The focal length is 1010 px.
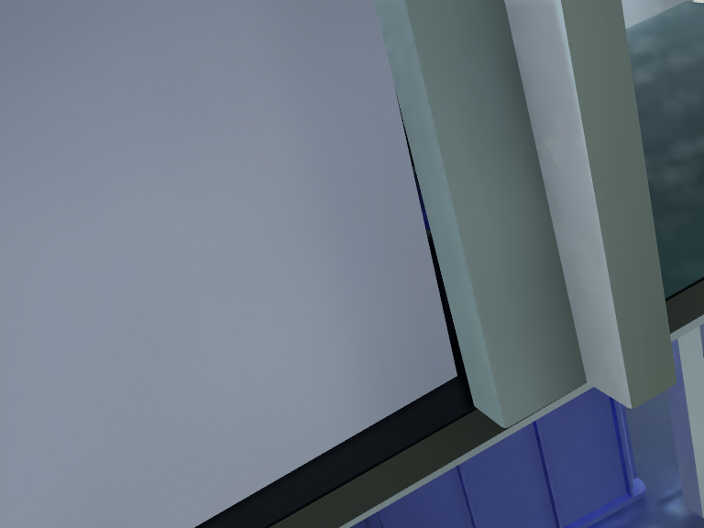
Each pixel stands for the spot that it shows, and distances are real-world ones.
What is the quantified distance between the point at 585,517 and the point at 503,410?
100.1 centimetres

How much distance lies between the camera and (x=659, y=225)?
0.807m

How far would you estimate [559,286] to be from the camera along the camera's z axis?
2.029ft

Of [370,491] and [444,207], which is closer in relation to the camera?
[444,207]

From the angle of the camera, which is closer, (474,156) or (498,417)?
(474,156)

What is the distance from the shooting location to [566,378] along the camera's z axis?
64.4 centimetres

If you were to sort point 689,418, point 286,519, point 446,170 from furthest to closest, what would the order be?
point 689,418
point 286,519
point 446,170

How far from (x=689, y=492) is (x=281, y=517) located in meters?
1.070

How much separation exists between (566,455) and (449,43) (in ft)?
3.512

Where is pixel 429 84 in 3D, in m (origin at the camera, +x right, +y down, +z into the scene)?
(0.041, -0.095, 0.536)

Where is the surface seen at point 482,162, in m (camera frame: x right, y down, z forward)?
(0.073, -0.057, 0.566)

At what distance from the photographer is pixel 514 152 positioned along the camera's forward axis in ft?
1.882

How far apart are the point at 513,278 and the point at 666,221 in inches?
10.43

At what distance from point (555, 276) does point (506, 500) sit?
0.929m

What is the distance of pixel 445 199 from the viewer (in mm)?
569

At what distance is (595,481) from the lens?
153.4 cm

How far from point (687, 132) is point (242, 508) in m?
0.567

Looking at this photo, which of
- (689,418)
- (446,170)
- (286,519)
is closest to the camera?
(446,170)

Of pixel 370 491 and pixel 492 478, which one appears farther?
pixel 492 478

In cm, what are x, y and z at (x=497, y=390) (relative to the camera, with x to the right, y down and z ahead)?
(9.0, 7.8, 62.2)

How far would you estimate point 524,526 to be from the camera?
150.8cm

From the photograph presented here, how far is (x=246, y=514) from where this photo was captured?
62.8cm

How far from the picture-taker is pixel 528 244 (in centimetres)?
59.8
